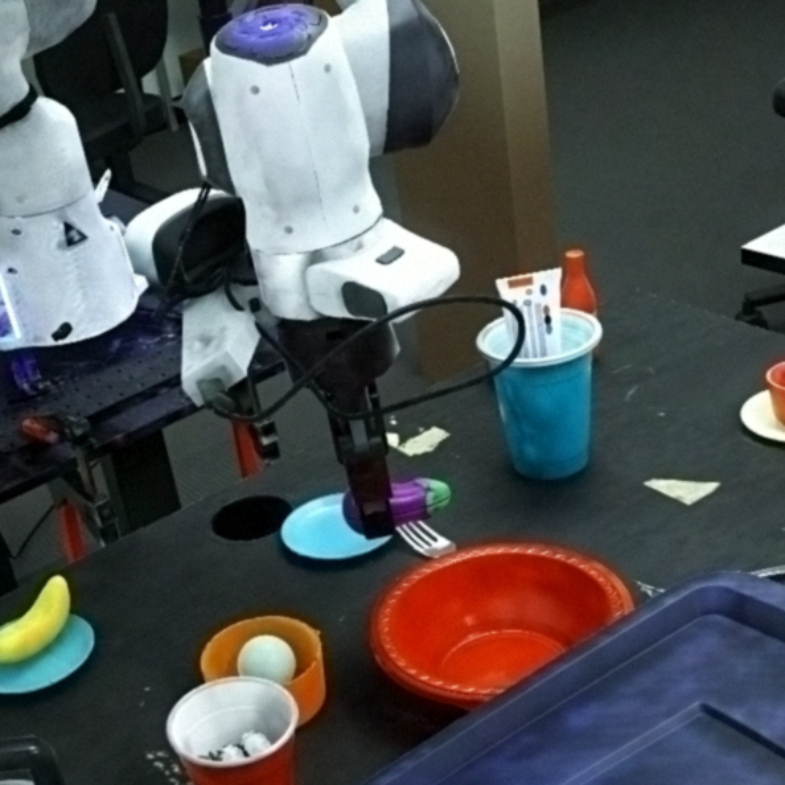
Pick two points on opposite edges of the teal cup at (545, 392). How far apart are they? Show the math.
Physical size ≈ 7.8 cm
Edges: (495, 387), (590, 398)
Apparent size = sqrt((590 - 495)^2 + (398 - 387)^2) = 96 px
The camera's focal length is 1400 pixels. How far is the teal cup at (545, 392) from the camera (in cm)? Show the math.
Depth = focal length * physical size / apparent size = 1400 * 7.8 / 96 = 113.8 cm
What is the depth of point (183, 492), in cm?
278.9
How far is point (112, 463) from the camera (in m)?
1.52
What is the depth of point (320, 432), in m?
2.89
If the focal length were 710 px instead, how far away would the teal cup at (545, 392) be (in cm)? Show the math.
Depth = focal length * physical size / apparent size = 710 * 7.8 / 96 = 57.7 cm
